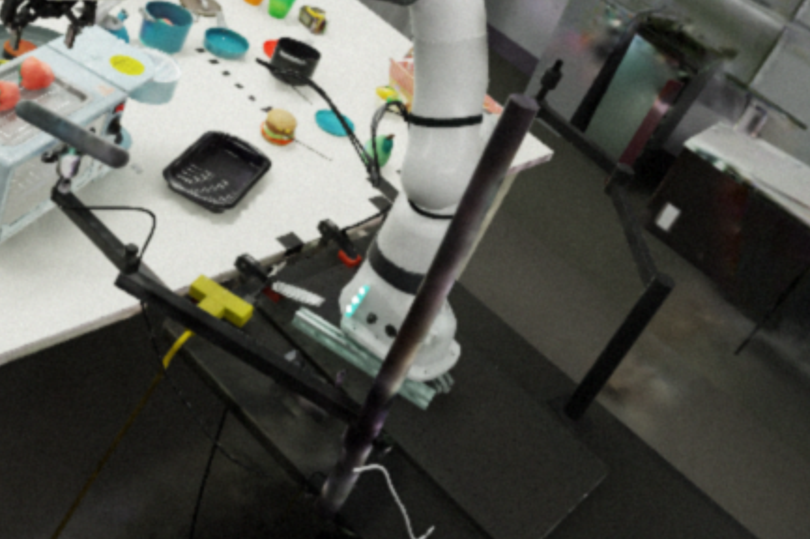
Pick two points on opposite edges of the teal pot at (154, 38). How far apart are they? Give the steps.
Physical size ≈ 11.0 cm
Opposite edges: (142, 19), (188, 34)
Apparent size = sqrt((188 - 142)^2 + (34 - 19)^2) = 48 px
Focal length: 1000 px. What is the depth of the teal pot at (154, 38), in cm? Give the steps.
Depth = focal length * physical size / apparent size = 1000 * 11.0 / 48 = 229.2 cm
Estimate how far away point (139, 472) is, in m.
2.268
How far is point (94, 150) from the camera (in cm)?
137.9
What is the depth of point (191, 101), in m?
2.169
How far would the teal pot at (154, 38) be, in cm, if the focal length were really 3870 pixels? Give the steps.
Depth = focal length * physical size / apparent size = 3870 * 11.0 / 48 = 886.9 cm
